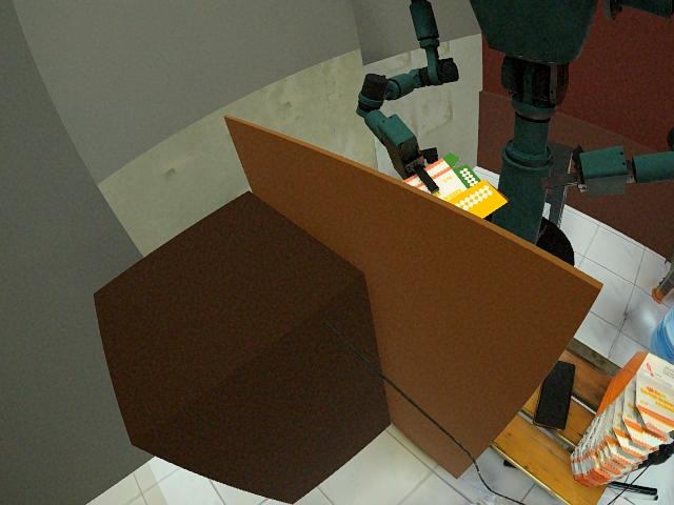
Question: How far from the camera would you say the takeaway meal boxes near (659, 407) is?
Answer: approximately 351 millimetres

Question: What distance is the surface at (623, 471) from the camera at?
Answer: approximately 359 millimetres

Question: Does the black phone near (558, 397) lie farther from the camera than the surface at (563, 179)? Yes or no?
Answer: yes

Question: Range to the surface at (586, 16)?
Answer: approximately 430 millimetres

Question: Find the depth of the surface at (516, 84).
Answer: approximately 705 millimetres

Question: Depth to the surface at (558, 86), please.
Answer: approximately 623 millimetres

Question: Estimate the distance from the camera to the surface at (581, 173).
Answer: approximately 414 millimetres

